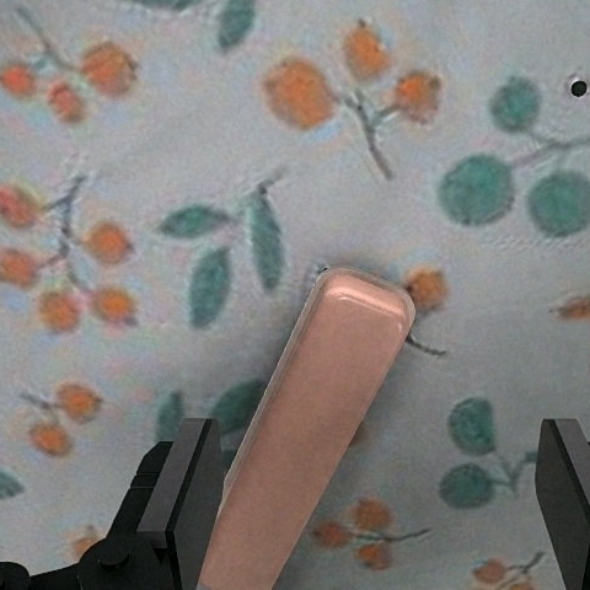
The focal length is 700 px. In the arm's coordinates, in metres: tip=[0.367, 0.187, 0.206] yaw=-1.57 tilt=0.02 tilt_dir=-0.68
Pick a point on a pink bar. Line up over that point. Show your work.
Pink bar: at (309, 449)
Spot straight below the gripper: (370, 219)
Error right in the image ≈ -0.030 m
Error up in the image ≈ -0.107 m
Image right, in the arm's axes = (cos(yaw), sin(yaw)) = (cos(-1.57), sin(-1.57)) = (0.001, -1.000)
Image up, in the arm's axes = (-sin(yaw), cos(yaw)) = (1.000, 0.001)
Move = error right * image right + error up * image up = -0.030 * (0.001, -1.000) + (-0.107) * (1.000, 0.001) = (-0.107, 0.030) m
New position = tip + move = (0.367, 0.187) + (-0.107, 0.030) = (0.260, 0.217) m
Distance to move = sqrt((-0.107)^2 + 0.030^2) = 0.111 m
Lined up before moving (within 0.02 m)? 0.111 >= 0.02, so no
